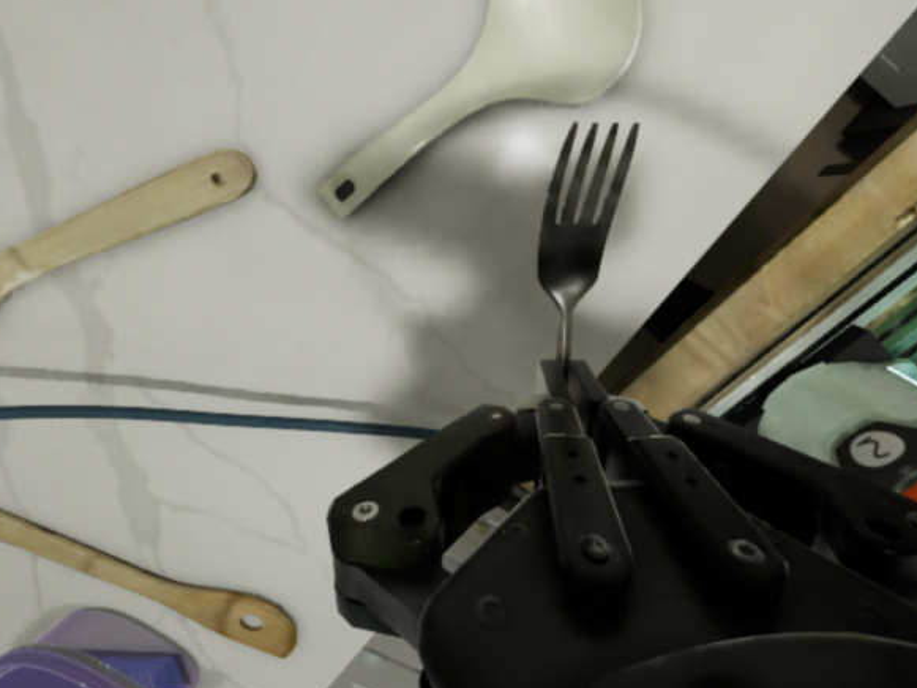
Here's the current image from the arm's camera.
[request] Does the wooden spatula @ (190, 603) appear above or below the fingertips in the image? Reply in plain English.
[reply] The wooden spatula @ (190, 603) appears below the fingertips in the image.
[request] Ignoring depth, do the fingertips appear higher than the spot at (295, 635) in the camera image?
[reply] Yes.
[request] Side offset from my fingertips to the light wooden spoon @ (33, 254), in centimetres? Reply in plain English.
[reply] The lateral move that lines the hand up with the light wooden spoon @ (33, 254) is 31.0 centimetres to the left.
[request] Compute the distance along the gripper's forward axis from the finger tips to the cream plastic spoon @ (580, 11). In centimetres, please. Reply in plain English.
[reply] Along the gripper's pointing direction, the cream plastic spoon @ (580, 11) lies ahead of the fingertips by 10.0 centimetres.
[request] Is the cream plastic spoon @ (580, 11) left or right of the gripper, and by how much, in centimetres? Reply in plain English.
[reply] I need to move sideways to line up with the cream plastic spoon @ (580, 11), and the move is 1.7 centimetres to the right.
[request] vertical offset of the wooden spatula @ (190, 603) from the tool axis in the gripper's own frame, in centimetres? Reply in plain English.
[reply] For the arm to point straight at the wooden spatula @ (190, 603), its up/down shift in the gripper's own frame is 26.7 centimetres down.
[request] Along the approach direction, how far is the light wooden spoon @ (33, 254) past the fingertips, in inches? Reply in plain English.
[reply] Along where the gripper points, the separation between its tips and the light wooden spoon @ (33, 254) is 4.2 inches.
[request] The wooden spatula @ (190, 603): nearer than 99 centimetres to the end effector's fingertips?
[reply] yes
